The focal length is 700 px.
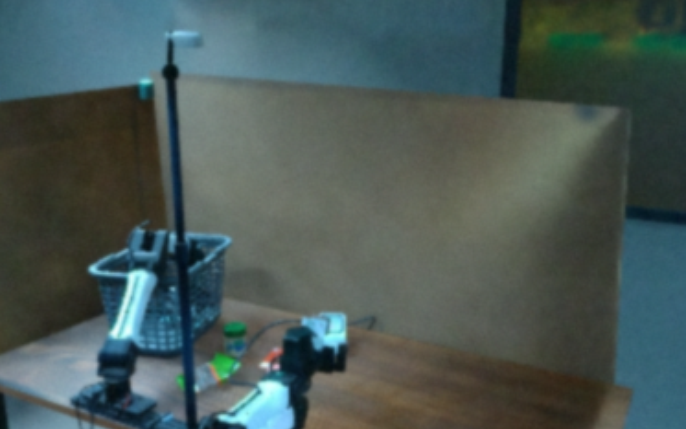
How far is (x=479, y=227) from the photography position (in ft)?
6.608

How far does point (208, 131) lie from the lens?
7.957 ft

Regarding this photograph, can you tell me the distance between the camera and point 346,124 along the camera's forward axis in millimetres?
2155

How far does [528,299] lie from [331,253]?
0.655 m

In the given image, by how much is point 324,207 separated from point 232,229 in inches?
15.61

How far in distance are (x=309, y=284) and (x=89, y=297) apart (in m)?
0.736

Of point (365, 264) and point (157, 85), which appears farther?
point (157, 85)

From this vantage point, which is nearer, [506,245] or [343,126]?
[506,245]

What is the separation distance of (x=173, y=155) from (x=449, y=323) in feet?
3.442

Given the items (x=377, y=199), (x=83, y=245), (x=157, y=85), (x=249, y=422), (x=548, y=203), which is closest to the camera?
(x=249, y=422)

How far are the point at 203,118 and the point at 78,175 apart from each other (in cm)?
45.0

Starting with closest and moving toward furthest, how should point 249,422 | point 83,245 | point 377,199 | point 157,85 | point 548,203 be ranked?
point 249,422, point 548,203, point 377,199, point 83,245, point 157,85

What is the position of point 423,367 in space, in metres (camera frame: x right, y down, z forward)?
(0.236, 0.445, 2.015)

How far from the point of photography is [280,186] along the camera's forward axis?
2328 millimetres

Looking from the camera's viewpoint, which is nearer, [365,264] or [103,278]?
[103,278]

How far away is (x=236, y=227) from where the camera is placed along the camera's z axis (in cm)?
245.7

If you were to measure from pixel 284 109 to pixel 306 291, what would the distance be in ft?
2.014

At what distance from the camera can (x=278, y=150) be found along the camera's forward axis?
2299mm

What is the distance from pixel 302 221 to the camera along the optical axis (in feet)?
7.594

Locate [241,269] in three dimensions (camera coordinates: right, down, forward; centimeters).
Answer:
(-35.9, 19.7, 248.7)

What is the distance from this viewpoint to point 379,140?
83.14 inches

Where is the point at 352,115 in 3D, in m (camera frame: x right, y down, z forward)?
(0.029, -0.304, 2.139)

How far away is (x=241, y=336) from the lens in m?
2.066
